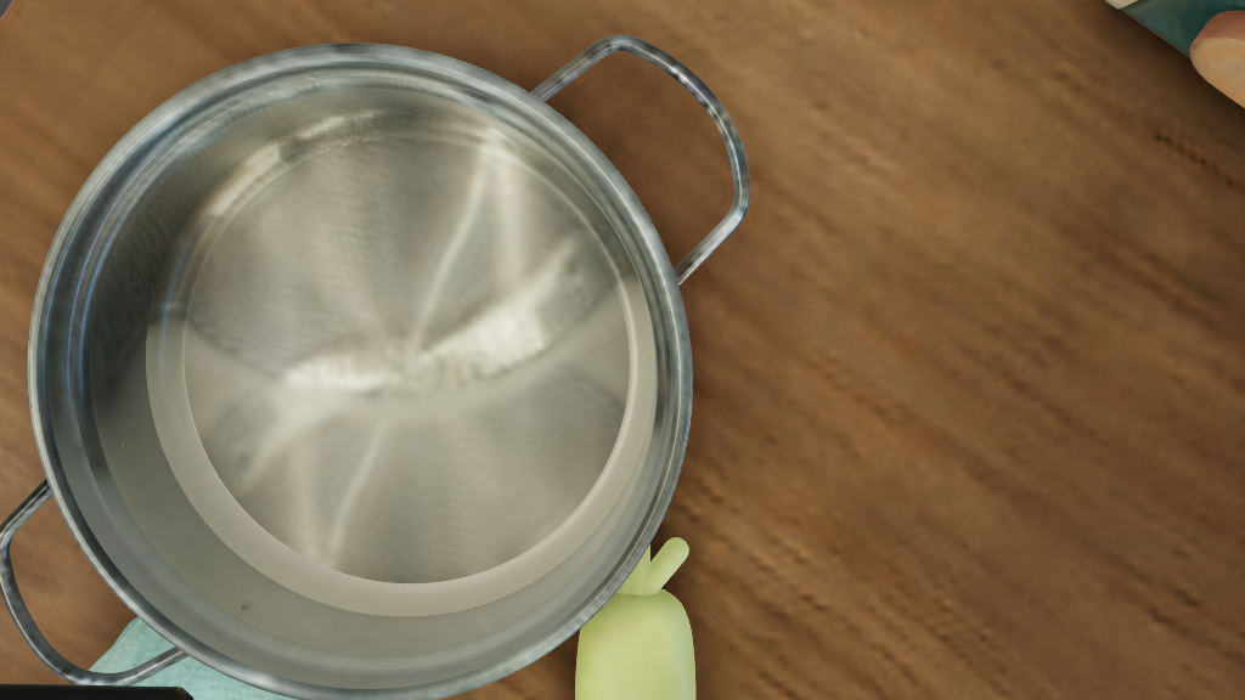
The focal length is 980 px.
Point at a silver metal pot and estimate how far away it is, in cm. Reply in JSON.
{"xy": [369, 365], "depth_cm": 17.6}
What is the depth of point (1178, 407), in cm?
17.6
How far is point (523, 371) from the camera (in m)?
0.176
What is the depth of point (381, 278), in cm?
17.5
